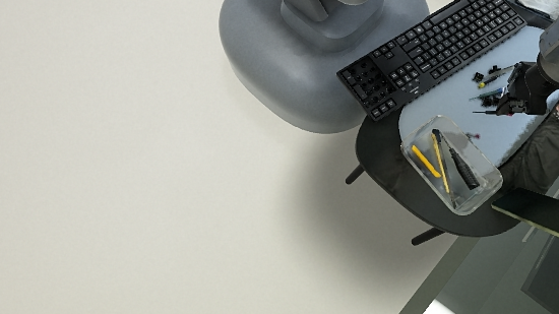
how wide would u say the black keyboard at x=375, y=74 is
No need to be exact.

14 cm

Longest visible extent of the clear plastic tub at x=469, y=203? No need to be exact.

17 cm

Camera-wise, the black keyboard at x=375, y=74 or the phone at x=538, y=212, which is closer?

the phone

